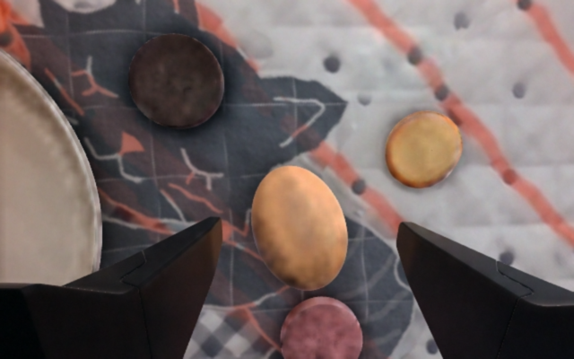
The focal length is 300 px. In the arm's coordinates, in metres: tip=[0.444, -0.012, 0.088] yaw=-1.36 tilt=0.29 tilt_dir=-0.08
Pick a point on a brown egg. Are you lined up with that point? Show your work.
Brown egg: pixel (310, 243)
Spot straight below the gripper: (306, 226)
Error right in the image ≈ 0.002 m
Error up in the image ≈ -0.008 m
Image right, in the arm's axes = (cos(yaw), sin(yaw)) = (cos(-1.36), sin(-1.36)) = (0.209, -0.978)
Image up, in the arm's axes = (-sin(yaw), cos(yaw)) = (0.978, 0.209)
Move = error right × image right + error up × image up = 0.002 × (0.209, -0.978) + (-0.008) × (0.978, 0.209) = (-0.007, -0.004) m
New position = tip + move = (0.444, -0.012) + (-0.007, -0.004) = (0.437, -0.016) m
Length of the move = √((-0.007)² + (-0.004)²) = 0.008 m
Lined up (within 0.02 m)? 0.008 < 0.02, so yes
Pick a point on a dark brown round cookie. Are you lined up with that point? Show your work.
Dark brown round cookie: pixel (175, 81)
Spot straight below the gripper: (306, 226)
Error right in the image ≈ -0.061 m
Error up in the image ≈ 0.063 m
Image right, in the arm's axes = (cos(yaw), sin(yaw)) = (cos(-1.36), sin(-1.36)) = (0.209, -0.978)
Image up, in the arm's axes = (-sin(yaw), cos(yaw)) = (0.978, 0.209)
Move = error right × image right + error up × image up = -0.061 × (0.209, -0.978) + 0.063 × (0.978, 0.209) = (0.049, 0.073) m
New position = tip + move = (0.444, -0.012) + (0.049, 0.073) = (0.493, 0.061) m
Length of the move = √(0.049² + 0.073²) = 0.088 m
Lined up (within 0.02 m)? 0.088 ≥ 0.02, so no
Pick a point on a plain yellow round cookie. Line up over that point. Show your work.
Plain yellow round cookie: pixel (430, 137)
Spot straight below the gripper: (306, 226)
Error right in the image ≈ 0.070 m
Error up in the image ≈ 0.040 m
Image right, in the arm's axes = (cos(yaw), sin(yaw)) = (cos(-1.36), sin(-1.36)) = (0.209, -0.978)
Image up, in the arm's axes = (-sin(yaw), cos(yaw)) = (0.978, 0.209)
Move = error right × image right + error up × image up = 0.070 × (0.209, -0.978) + 0.040 × (0.978, 0.209) = (0.054, -0.060) m
New position = tip + move = (0.444, -0.012) + (0.054, -0.060) = (0.498, -0.072) m
Length of the move = √(0.054² + (-0.060)²) = 0.081 m
Lined up already (within 0.02 m)? 0.081 ≥ 0.02, so no
